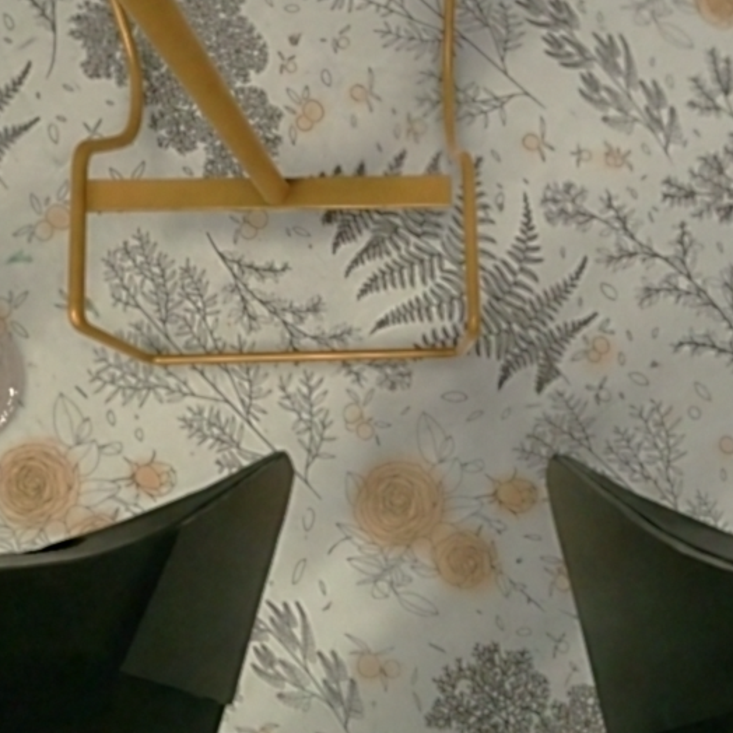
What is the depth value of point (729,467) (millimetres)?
189 millimetres
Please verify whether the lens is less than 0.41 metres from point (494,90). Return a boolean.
True
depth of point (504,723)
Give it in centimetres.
18.7 centimetres
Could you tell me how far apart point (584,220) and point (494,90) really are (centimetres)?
7.9 centimetres
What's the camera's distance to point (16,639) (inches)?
2.3 inches
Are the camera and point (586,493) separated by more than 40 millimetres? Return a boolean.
True
